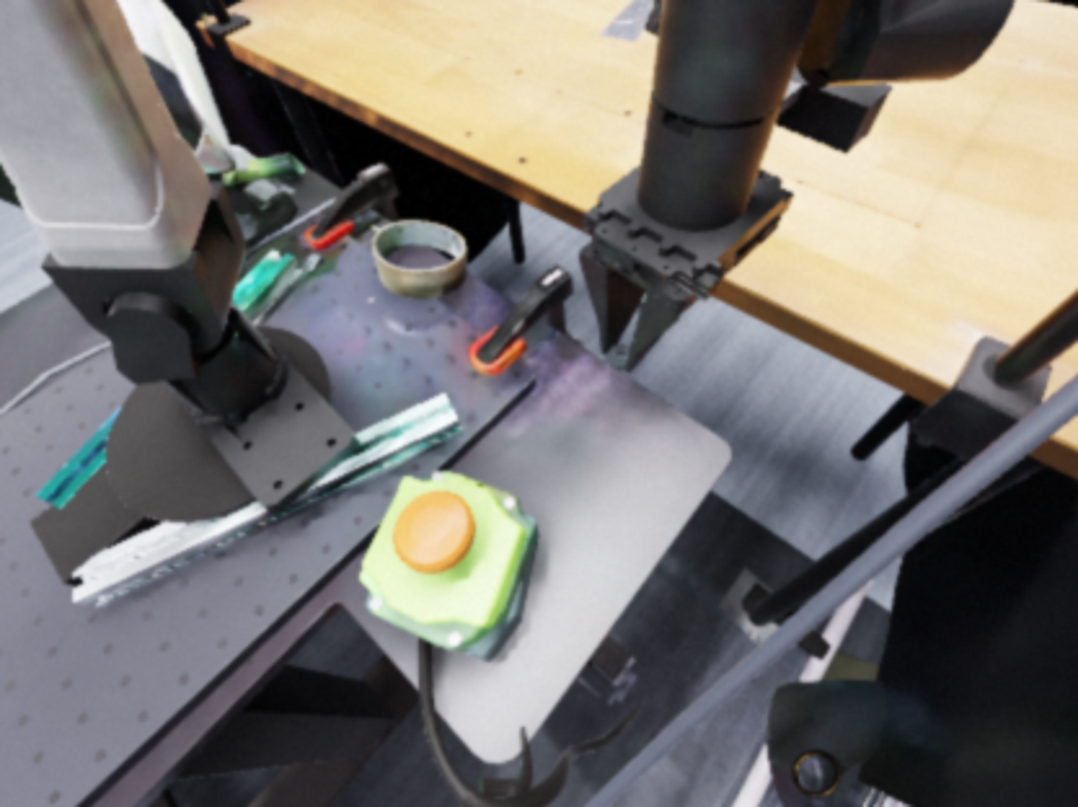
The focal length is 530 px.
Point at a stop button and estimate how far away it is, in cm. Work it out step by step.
Location: (482, 539)
Edge pixels: (420, 636), (493, 486)
Apparent size = √((493 − 420)² + (636 − 486)²) = 167 px
True size ≈ 8.9 cm
Depth = focal length × true size / apparent size = 530 × 8.9 / 167 = 28.2 cm
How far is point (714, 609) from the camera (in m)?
1.088
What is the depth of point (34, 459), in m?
0.399
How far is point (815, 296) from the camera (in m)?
0.414
